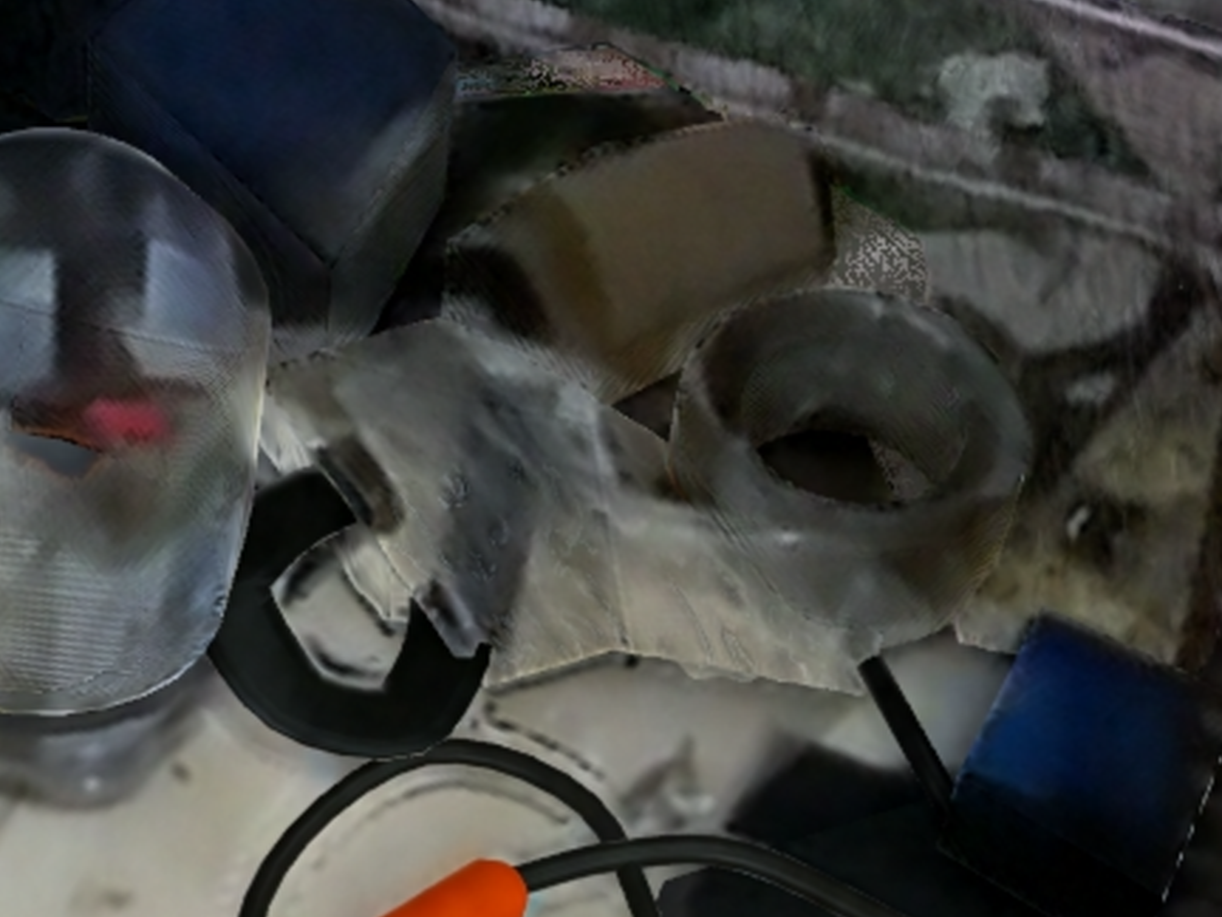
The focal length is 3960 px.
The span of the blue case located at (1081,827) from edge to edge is 0.058 m.
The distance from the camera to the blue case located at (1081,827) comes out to 0.979 m.
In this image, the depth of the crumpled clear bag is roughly 1.028 m.
